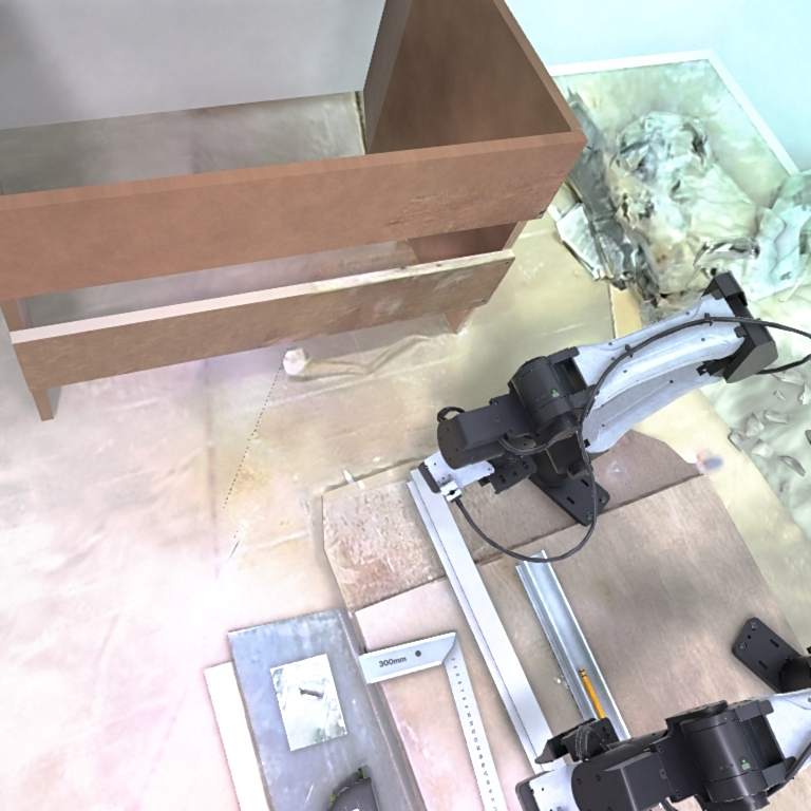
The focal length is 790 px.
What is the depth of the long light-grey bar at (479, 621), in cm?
109.6
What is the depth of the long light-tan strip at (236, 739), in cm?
94.3
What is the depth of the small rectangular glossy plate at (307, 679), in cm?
95.9
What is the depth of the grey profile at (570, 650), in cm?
111.5
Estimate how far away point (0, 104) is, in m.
1.249
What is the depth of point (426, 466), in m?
0.968
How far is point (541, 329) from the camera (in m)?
1.380
